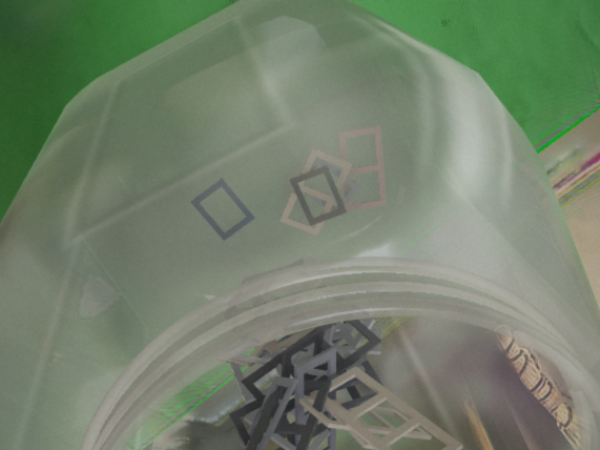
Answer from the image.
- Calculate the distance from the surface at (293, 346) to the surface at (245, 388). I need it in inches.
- 0.9 in
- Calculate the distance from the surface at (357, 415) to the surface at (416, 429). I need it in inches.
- 1.0 in
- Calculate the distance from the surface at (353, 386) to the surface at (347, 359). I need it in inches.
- 0.3 in
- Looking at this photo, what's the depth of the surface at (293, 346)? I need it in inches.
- 7.7 in
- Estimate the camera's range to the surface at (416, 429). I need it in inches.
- 7.8 in
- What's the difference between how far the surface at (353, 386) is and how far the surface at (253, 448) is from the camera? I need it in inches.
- 1.1 in
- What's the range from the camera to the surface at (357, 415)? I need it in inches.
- 7.1 in
